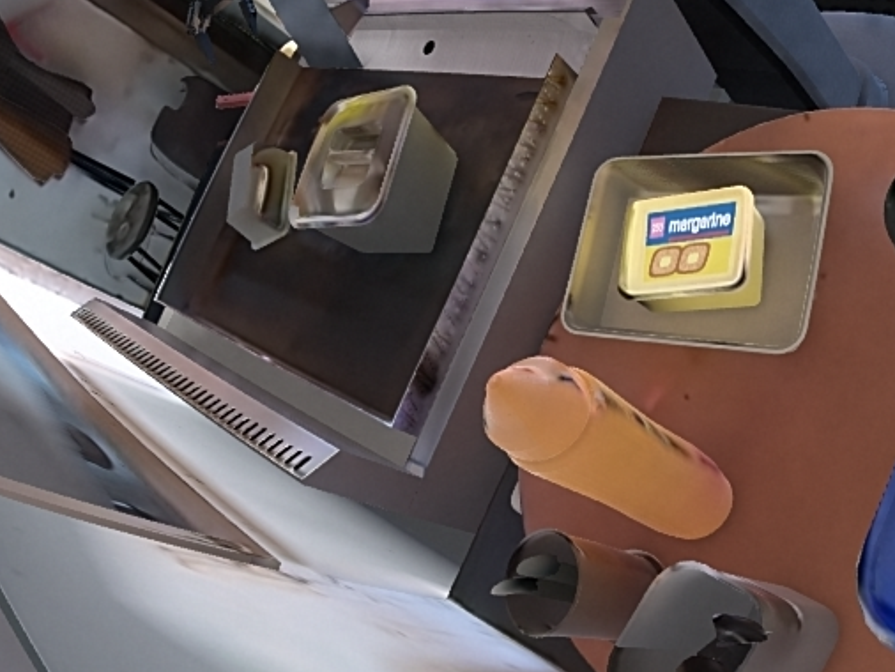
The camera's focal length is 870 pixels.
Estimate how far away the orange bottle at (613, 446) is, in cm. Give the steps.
Physical size ≈ 7.1 cm
Endpoints: (582, 494), (637, 410)
Size in pixels = √((637 − 582)² + (494 − 410)²) = 100 px
Distance = focal length × physical size / size in pixels = 870 × 7.1 / 100 = 61.8 cm
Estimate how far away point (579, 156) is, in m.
0.902
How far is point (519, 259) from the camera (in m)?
0.868
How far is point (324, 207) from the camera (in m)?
0.924
